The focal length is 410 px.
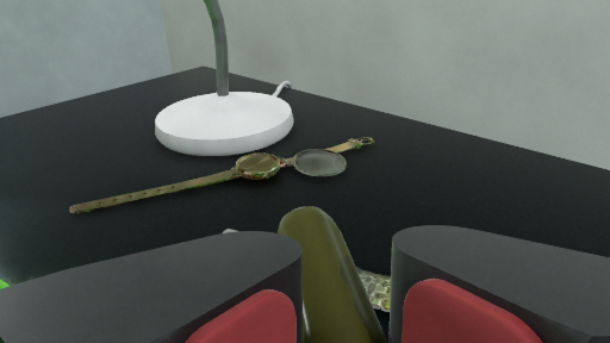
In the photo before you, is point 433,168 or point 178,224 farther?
point 433,168

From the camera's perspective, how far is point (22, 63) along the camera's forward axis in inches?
17.28

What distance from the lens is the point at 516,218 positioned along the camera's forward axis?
23.5cm

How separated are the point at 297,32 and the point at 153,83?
594 mm

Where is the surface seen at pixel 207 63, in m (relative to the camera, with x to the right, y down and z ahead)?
(-0.308, -0.342, 1.290)

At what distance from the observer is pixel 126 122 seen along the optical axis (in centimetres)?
37.9

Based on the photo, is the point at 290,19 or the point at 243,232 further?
the point at 290,19

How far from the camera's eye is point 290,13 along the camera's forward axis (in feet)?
3.27

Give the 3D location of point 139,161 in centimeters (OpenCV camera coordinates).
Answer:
(-12.5, -0.8, 30.7)

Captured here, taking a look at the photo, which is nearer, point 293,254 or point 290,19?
point 293,254

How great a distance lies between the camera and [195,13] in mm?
1234

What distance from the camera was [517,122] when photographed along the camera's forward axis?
74.6 cm

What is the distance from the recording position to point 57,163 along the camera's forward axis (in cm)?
30.6

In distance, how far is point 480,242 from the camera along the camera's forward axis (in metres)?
0.09

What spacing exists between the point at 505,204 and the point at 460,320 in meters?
0.20

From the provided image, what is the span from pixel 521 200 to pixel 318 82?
2.668 ft

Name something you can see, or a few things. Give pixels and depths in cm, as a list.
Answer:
- gold watch [247,168]: 28.0 cm
- watch back cover [317,157]: 30.0 cm
- white lamp [216,128]: 31.6 cm

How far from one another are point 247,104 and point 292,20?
723 millimetres
